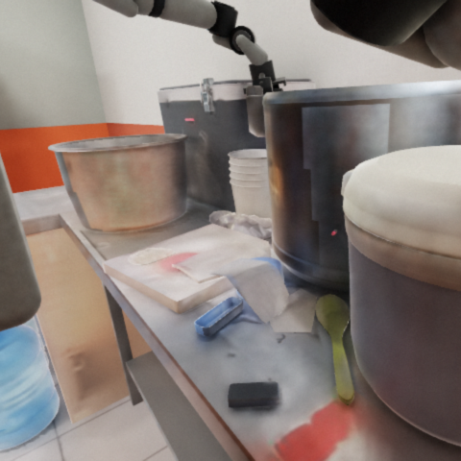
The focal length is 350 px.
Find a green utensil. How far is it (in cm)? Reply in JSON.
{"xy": [332, 313], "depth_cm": 52.3}
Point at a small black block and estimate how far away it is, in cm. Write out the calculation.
Position in the image: (271, 396)
Endpoints: (227, 395), (279, 393)
Span in the image = sqrt((279 - 227)**2 + (395 - 393)**2) = 52 px
Physical span ~ 5.5 cm
Distance = focal length * physical span / span in the image = 350 * 5.5 / 52 = 37.0 cm
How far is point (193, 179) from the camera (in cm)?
117.8
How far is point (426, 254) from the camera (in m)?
0.253
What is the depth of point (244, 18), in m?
1.411
